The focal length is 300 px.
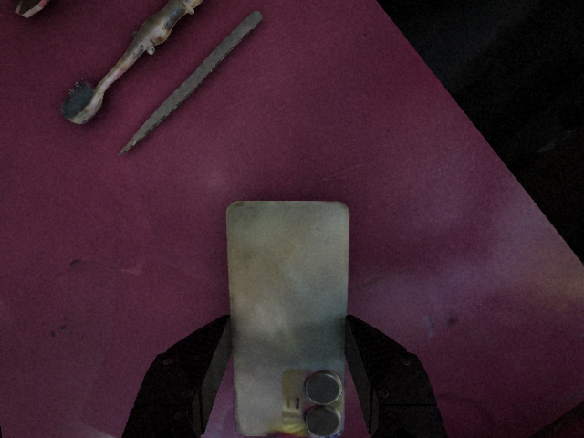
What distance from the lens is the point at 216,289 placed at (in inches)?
9.37

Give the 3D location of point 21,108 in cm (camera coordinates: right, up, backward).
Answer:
(-19.1, 7.8, -21.5)

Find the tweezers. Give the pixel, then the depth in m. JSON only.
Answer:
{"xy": [153, 121], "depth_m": 0.210}

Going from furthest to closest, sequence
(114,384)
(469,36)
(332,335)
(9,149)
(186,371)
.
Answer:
(469,36)
(114,384)
(9,149)
(332,335)
(186,371)

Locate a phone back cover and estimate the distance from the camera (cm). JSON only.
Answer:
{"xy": [282, 366], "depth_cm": 20.3}

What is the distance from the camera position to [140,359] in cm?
24.9

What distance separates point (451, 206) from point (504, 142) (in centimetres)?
53.9

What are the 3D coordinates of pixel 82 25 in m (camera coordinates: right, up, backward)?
(-0.142, 0.131, -0.206)

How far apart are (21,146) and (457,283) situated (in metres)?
0.340

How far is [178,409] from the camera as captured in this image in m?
0.122

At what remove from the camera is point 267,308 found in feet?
0.642

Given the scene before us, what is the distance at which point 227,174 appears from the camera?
222 mm

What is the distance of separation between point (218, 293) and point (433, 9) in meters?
0.668

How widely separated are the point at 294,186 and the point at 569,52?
28.71 inches

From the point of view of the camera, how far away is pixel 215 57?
205mm

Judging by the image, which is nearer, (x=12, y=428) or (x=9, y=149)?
(x=9, y=149)

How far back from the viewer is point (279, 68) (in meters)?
0.210

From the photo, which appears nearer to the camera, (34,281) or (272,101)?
(272,101)

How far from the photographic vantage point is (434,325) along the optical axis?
242 millimetres
